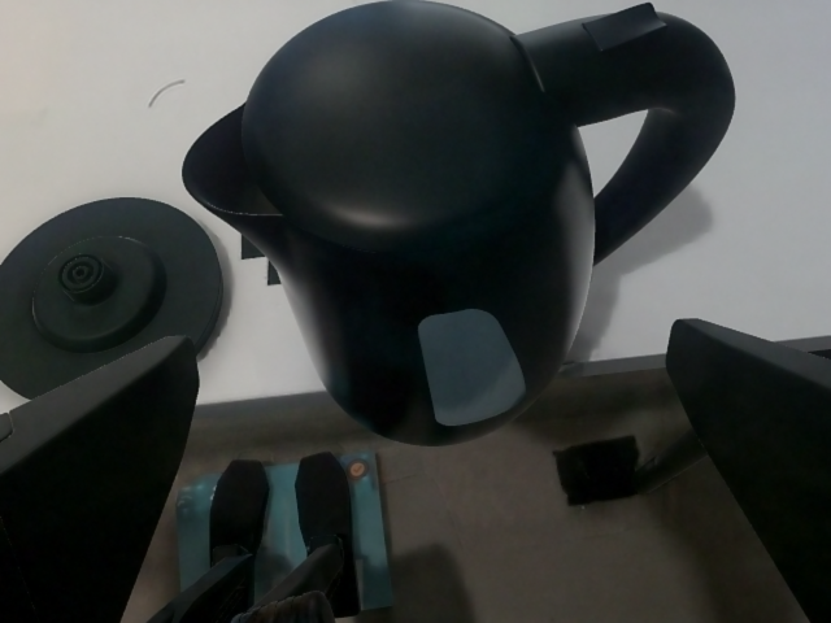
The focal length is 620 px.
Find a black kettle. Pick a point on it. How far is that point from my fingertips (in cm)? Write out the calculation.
Where the fingertips would meet: pixel (437, 355), depth ≈ 11.5 cm
Black kettle: pixel (423, 327), depth ≈ 22.9 cm
Forward = object depth − fingertip depth = 22.9 − 11.5 = 11.4 cm
Right of the fingertips ≈ -0.1 cm
Down from the fingertips ≈ -0.2 cm
Total distance = √(forward² + right² + down²) = √(11.4² + (-0.1)² + (-0.2)²) = 11.4 cm
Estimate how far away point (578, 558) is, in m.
1.038
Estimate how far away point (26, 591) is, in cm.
6.5
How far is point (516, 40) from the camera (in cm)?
22.1
